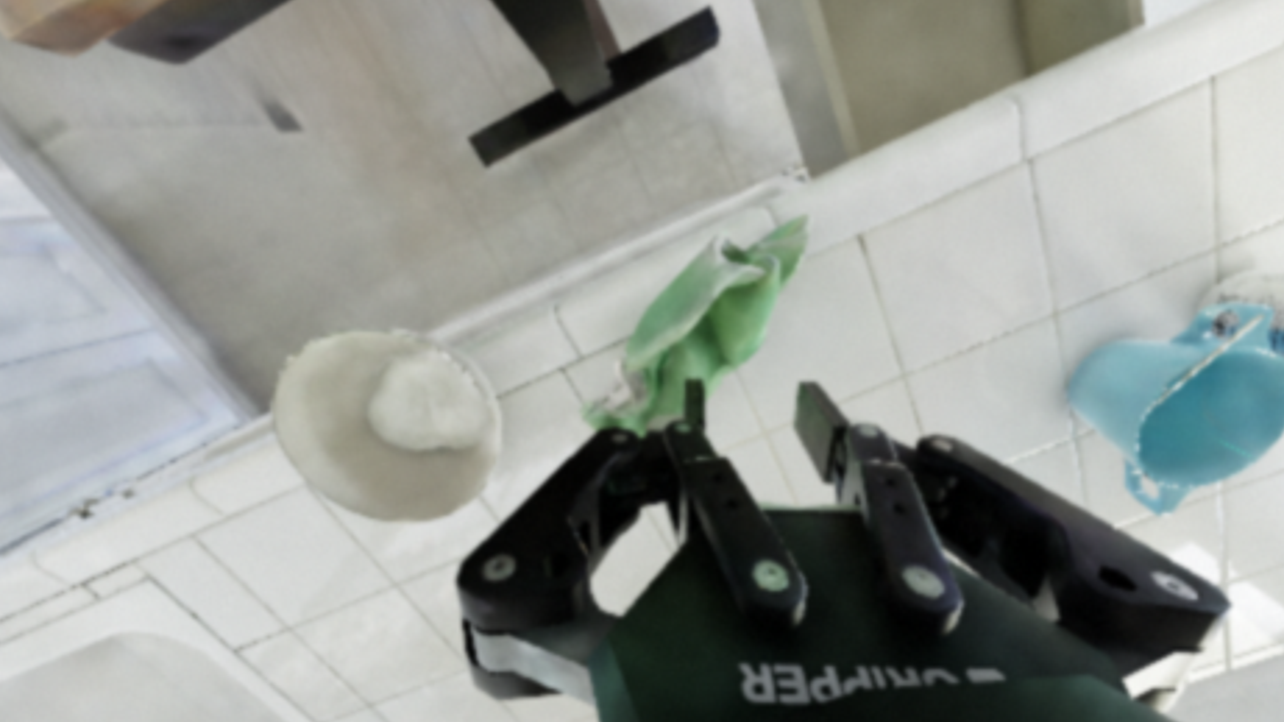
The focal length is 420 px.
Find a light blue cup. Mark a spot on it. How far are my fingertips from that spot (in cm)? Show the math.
Where the fingertips would meet: pixel (750, 402), depth ≈ 17.1 cm
Light blue cup: pixel (1224, 430), depth ≈ 28.3 cm
Forward = object depth − fingertip depth = 28.3 − 17.1 = 11.2 cm
Right of the fingertips ≈ 34.1 cm
Down from the fingertips ≈ 3.4 cm
Total distance = √(forward² + right² + down²) = √(11.2² + 34.1² + 3.4²) = 36.1 cm
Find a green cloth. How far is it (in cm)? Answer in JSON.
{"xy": [669, 335], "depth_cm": 17.2}
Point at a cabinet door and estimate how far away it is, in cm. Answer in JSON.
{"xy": [12, 291], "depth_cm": 88.4}
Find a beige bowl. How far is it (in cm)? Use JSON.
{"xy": [332, 416], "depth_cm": 26.8}
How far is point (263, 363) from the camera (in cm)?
123.2
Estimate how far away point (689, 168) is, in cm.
110.5
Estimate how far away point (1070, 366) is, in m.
0.314
